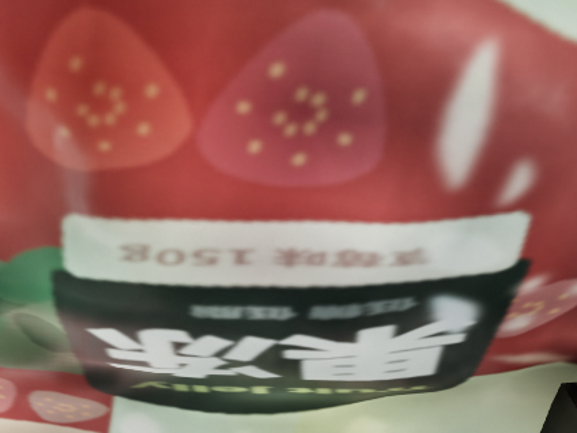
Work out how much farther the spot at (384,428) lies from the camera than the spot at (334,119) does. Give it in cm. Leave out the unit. 5.4
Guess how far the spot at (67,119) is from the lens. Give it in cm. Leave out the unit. 9.3
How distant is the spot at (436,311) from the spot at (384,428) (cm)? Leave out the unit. 3.8
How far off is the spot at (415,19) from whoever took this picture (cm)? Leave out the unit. 9.1
